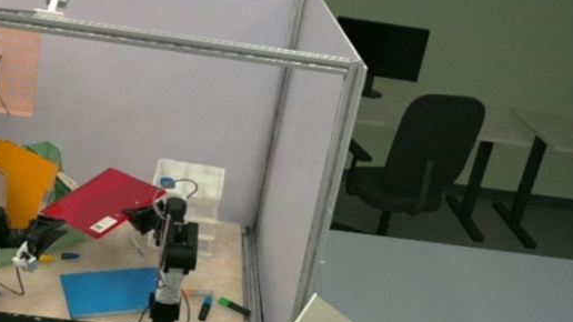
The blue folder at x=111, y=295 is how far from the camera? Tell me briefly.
The depth of the blue folder at x=111, y=295 is 7.0 feet.
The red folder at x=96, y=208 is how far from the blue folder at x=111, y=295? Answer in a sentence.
The red folder at x=96, y=208 lies at a distance from the blue folder at x=111, y=295 of about 0.9 feet.
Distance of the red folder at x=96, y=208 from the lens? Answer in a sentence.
The red folder at x=96, y=208 lies at roughly 7.1 feet from the camera.
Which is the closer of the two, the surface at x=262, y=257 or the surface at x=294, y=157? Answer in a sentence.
When the surface at x=262, y=257 and the surface at x=294, y=157 are compared by distance to the camera, the closer is the surface at x=294, y=157.
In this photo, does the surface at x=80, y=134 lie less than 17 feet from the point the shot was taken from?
Yes.
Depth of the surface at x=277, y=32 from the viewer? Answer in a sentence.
Seen from the camera, the surface at x=277, y=32 lies at a depth of 8.2 feet.
